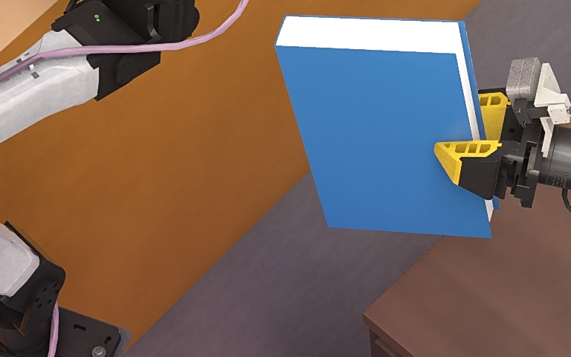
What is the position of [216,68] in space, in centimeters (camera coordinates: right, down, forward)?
(-8.7, -13.9, 259.9)

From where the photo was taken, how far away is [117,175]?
8.408 feet

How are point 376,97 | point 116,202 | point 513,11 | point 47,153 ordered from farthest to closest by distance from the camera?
point 513,11
point 116,202
point 47,153
point 376,97

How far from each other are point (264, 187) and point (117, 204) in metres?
0.371

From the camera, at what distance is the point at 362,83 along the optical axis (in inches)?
73.44

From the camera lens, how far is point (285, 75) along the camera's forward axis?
6.174 ft

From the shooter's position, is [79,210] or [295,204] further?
[295,204]

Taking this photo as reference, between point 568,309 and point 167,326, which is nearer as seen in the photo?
point 568,309

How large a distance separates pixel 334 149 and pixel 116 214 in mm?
727

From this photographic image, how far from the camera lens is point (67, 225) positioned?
2538mm

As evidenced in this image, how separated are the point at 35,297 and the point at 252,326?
2.713 feet

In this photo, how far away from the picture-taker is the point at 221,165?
2777mm

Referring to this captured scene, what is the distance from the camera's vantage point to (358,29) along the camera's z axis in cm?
184.9

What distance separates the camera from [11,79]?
189.2cm

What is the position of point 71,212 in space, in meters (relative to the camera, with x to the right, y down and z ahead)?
(-0.262, 0.041, 2.525)

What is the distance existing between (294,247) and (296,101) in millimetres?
1064

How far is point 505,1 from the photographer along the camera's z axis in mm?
3145
